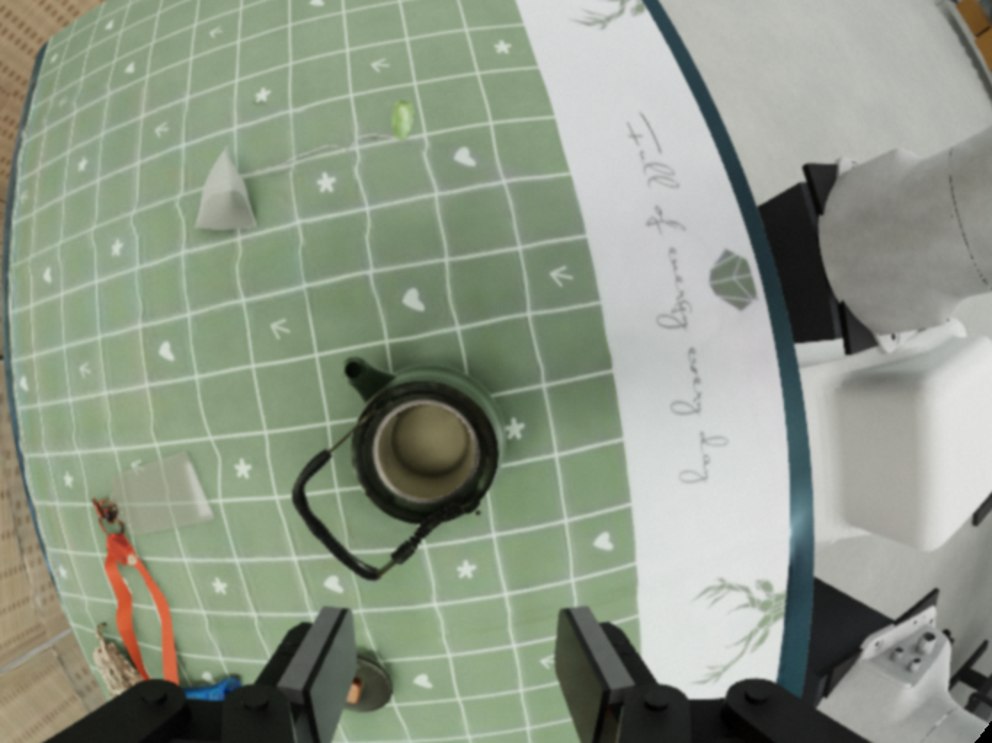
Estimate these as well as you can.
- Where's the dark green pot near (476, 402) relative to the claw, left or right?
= right
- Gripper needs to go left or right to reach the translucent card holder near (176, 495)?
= left
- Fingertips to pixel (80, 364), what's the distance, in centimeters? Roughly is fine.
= 38
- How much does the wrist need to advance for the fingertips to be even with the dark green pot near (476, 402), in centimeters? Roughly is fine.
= 14
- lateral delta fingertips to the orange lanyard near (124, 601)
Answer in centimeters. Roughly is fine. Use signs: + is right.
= -28
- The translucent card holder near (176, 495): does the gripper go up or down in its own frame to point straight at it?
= down
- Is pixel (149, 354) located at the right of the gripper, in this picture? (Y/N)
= N.
